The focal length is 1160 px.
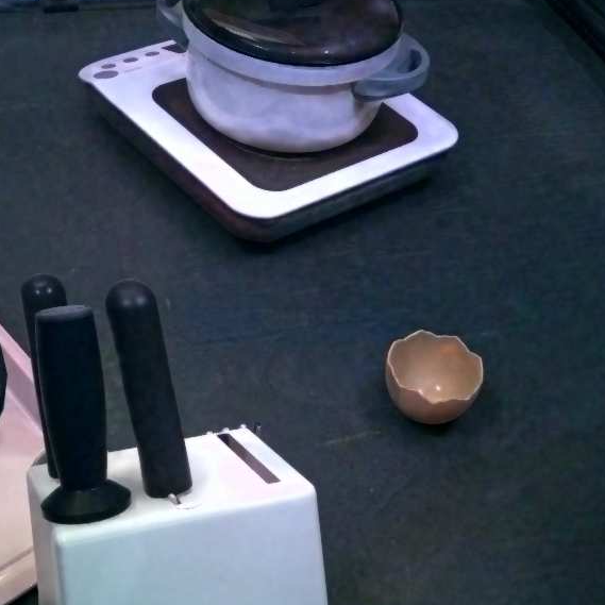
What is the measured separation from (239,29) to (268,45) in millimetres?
18

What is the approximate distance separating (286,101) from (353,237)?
84 mm

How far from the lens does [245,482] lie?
31.4 centimetres

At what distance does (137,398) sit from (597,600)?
242mm

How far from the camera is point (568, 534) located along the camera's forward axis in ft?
1.58

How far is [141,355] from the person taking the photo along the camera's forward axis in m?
0.30

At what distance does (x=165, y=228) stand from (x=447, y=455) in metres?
0.20

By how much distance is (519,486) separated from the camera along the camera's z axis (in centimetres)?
49.8

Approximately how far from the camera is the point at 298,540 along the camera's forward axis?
30.8 cm

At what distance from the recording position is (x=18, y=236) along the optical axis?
583 mm

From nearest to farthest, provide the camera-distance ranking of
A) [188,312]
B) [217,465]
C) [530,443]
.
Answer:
[217,465], [530,443], [188,312]

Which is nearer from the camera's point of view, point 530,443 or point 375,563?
point 375,563

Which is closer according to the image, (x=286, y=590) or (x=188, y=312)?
(x=286, y=590)

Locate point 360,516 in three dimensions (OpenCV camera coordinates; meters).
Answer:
(0.024, 0.088, 0.476)

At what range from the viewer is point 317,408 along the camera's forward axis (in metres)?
0.52

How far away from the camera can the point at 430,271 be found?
0.60 meters

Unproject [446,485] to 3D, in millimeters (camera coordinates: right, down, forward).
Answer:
(61, 78, 493)
